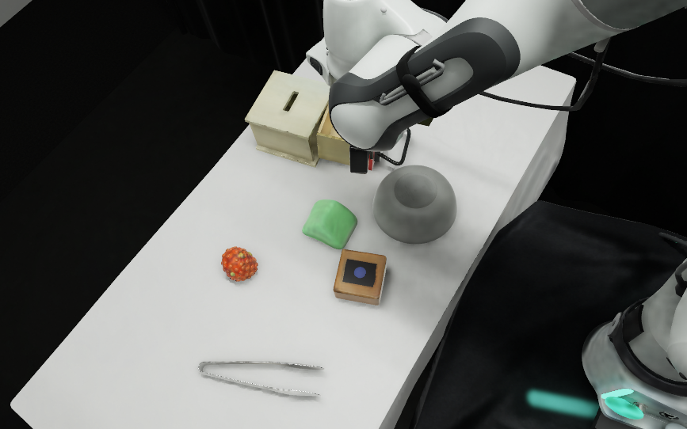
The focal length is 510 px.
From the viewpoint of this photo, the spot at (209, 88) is 2263 mm away.
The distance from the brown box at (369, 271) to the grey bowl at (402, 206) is 141 mm.
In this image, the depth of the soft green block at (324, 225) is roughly 984 mm.
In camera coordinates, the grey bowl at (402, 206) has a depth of 980 mm.
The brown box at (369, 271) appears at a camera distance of 948 mm.
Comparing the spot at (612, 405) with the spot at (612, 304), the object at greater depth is the spot at (612, 304).
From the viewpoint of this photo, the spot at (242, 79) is 2271 mm away.
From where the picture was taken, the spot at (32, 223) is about 1998 mm away.
